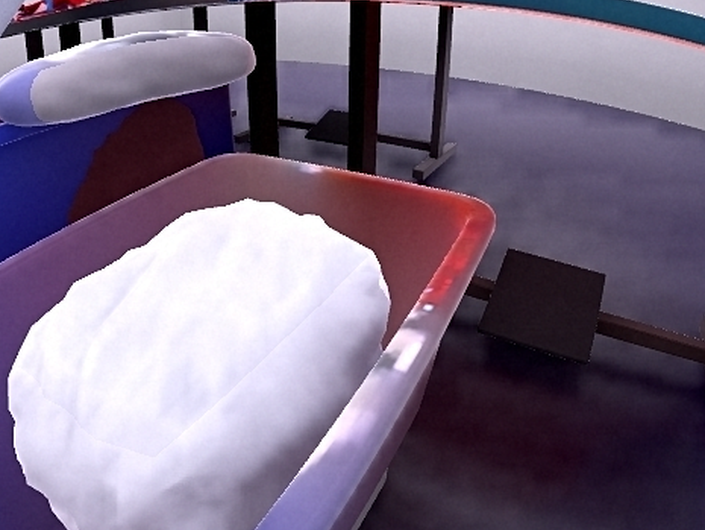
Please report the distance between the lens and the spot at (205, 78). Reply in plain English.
The camera sees the spot at (205, 78) at a depth of 445 millimetres.
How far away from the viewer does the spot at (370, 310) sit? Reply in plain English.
The spot at (370, 310) lies at roughly 402 millimetres from the camera.
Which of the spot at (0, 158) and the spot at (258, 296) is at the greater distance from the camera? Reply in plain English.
Of the two, the spot at (0, 158) and the spot at (258, 296), the farther is the spot at (0, 158).
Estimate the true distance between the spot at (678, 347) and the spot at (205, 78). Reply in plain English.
Measured in 3D, the distance from the spot at (678, 347) to the spot at (205, 78) is 973 millimetres.
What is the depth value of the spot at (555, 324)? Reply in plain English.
The spot at (555, 324) lies at roughly 882 millimetres from the camera.
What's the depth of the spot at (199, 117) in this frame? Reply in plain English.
The z-distance from the camera to the spot at (199, 117) is 600 millimetres.
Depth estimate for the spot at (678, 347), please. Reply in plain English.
The distance from the camera to the spot at (678, 347) comes out to 811 millimetres.
